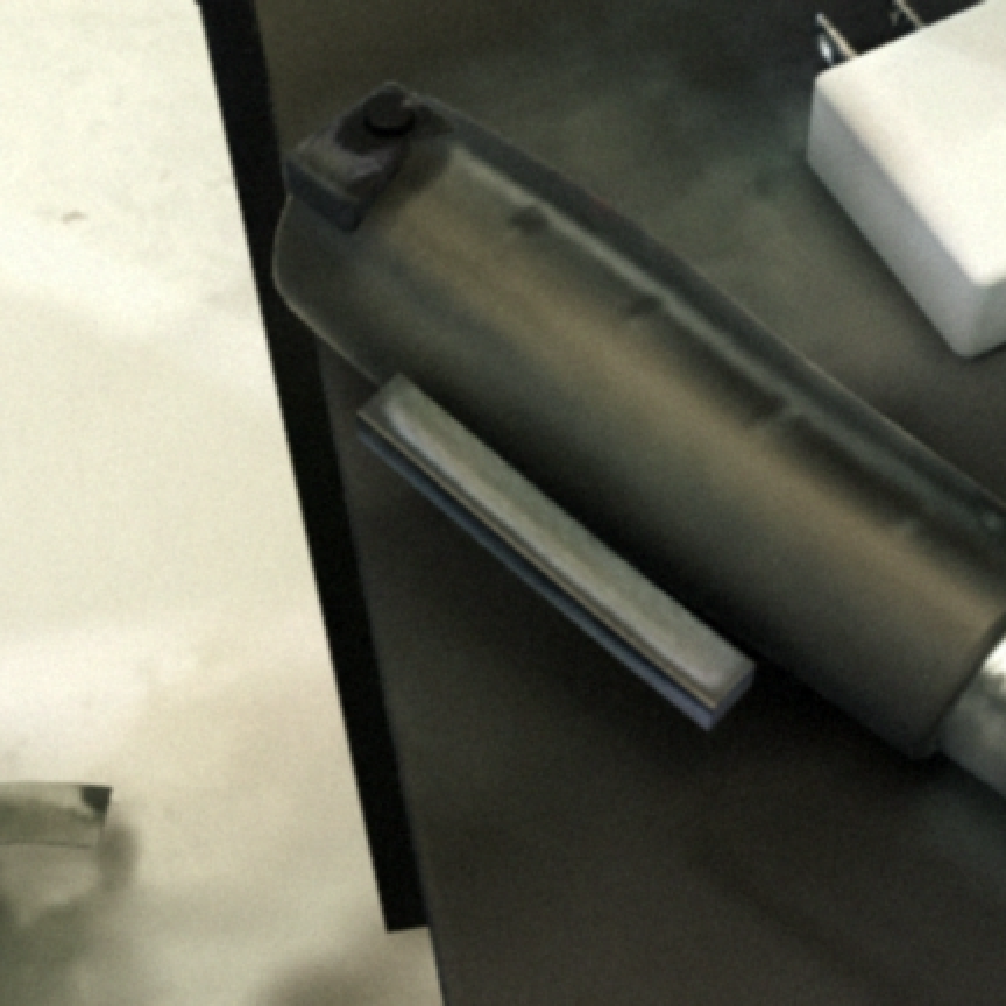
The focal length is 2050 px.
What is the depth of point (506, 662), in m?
0.29
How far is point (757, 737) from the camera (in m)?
0.28
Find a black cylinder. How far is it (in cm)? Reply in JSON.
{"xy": [792, 525], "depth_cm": 26.3}
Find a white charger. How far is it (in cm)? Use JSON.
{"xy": [1004, 147], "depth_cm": 30.7}
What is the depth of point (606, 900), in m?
0.28
